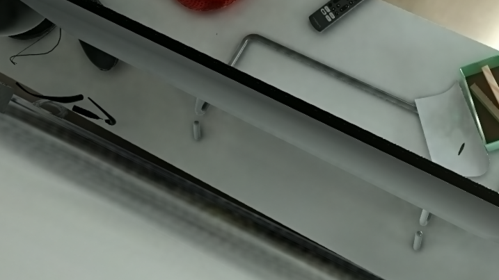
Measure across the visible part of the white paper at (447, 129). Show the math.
Real size: about 15.8 cm
Edge pixels: (434, 95), (467, 176)
Apparent size = sqrt((467 - 434)^2 + (176 - 95)^2) = 87 px
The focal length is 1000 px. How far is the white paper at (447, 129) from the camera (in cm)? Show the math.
Distance = focal length * real size / apparent size = 1000 * 15.8 / 87 = 181.6 cm
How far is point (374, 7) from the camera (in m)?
1.859
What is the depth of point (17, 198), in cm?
92.4
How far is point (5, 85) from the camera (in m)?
1.945
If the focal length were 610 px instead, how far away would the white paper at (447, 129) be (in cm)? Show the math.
Distance = focal length * real size / apparent size = 610 * 15.8 / 87 = 110.8 cm
